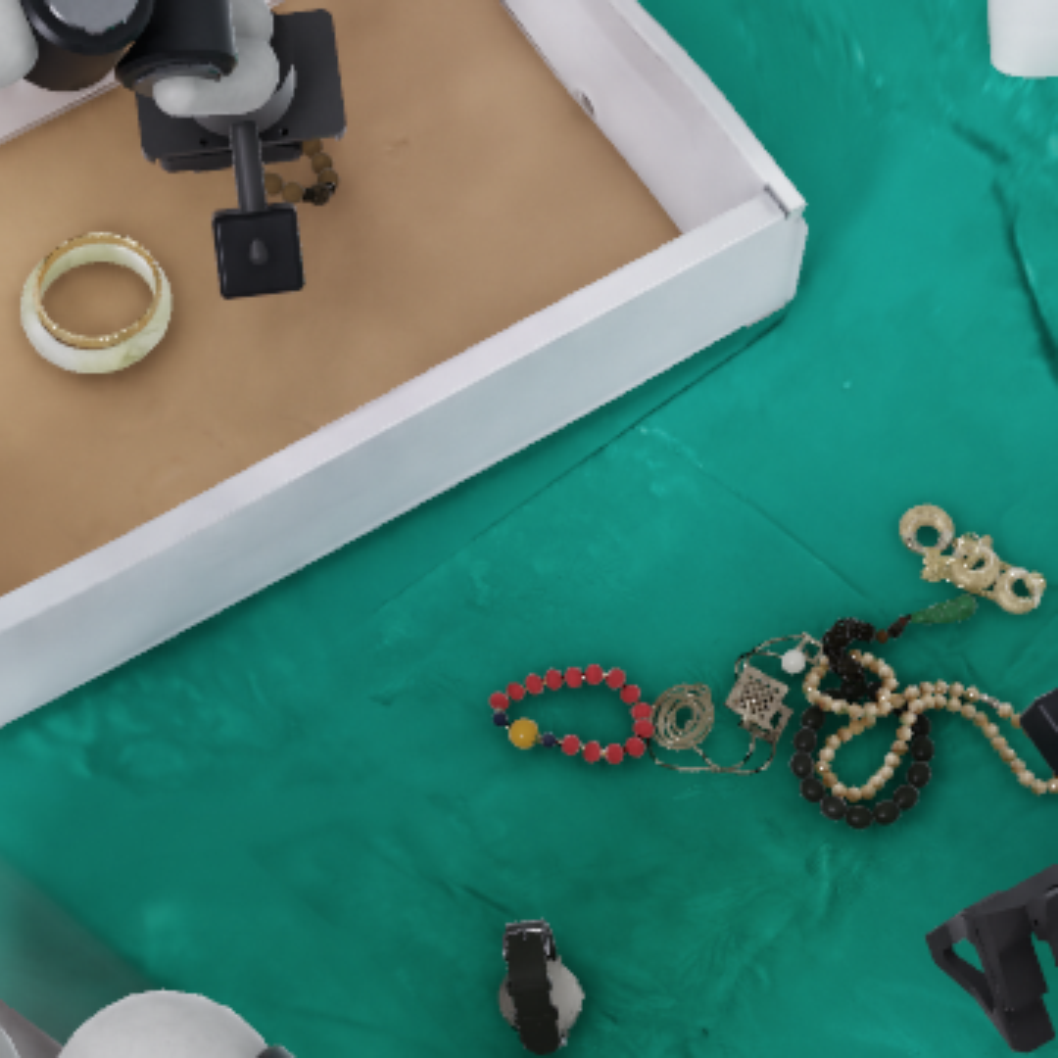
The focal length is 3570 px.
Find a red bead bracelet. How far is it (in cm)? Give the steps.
Location: (592, 750)
Endpoints: (488, 701), (649, 719)
Span in the image = √((649 - 488)² + (719 - 701)²) = 162 px
Actual span ≈ 7.9 cm
Distance from the camera = focal length × actual span / span in the image = 3570 × 7.9 / 162 = 174.1 cm
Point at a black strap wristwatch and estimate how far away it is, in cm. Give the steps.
Location: (559, 997)
Endpoints: (500, 1002), (567, 969)
Span in the image = √((567 - 500)² + (1002 - 969)²) = 75 px
Actual span ≈ 3.6 cm
Distance from the camera = focal length × actual span / span in the image = 3570 × 3.6 / 75 = 171.4 cm
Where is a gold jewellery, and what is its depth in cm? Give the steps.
Location: (915, 518)
Endpoints: (899, 525), (1036, 602)
Span in the image = √((1036 - 899)² + (602 - 525)²) = 157 px
Actual span ≈ 7.8 cm
Distance from the camera = focal length × actual span / span in the image = 3570 × 7.8 / 157 = 177.4 cm
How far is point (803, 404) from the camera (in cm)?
184.3
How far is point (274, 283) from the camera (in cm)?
174.9
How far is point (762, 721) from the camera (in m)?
1.753
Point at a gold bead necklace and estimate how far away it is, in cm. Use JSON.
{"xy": [856, 724], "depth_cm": 175.0}
